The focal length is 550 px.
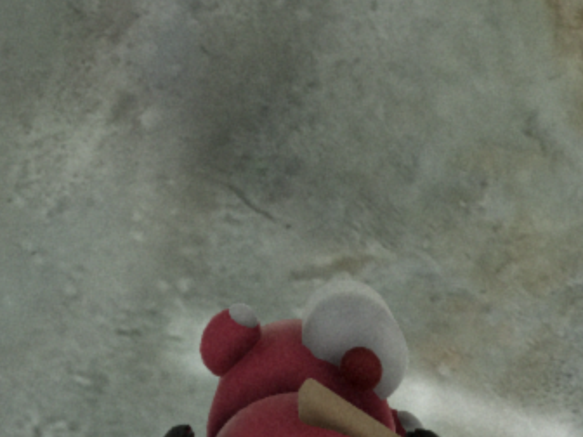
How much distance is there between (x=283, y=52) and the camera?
0.561 feet

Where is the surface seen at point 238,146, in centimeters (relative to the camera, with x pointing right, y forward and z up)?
(-1.7, 17.8, 2.4)

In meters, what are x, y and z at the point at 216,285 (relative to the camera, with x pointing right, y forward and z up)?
(-0.026, 0.189, -0.022)

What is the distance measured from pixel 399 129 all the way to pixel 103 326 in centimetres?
12.1

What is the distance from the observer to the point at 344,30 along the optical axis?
0.17 m

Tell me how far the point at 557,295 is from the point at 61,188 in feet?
0.55

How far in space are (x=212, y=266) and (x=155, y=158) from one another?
0.04m

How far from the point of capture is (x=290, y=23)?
169 millimetres

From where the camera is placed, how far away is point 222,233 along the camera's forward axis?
18.5 cm

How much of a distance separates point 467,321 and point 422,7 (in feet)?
0.34

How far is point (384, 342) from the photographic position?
108 millimetres

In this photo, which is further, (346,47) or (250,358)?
(346,47)

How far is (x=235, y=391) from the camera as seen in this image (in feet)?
0.35

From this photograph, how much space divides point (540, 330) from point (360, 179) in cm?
7.7

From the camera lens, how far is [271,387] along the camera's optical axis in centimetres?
10.3

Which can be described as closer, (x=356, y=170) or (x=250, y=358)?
(x=250, y=358)

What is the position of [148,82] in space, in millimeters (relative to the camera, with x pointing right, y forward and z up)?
(-47, 173, 44)

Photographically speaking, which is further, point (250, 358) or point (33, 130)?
point (33, 130)

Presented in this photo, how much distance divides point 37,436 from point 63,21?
14.6 centimetres

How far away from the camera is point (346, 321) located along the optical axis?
0.354 feet

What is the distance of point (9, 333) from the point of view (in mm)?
194
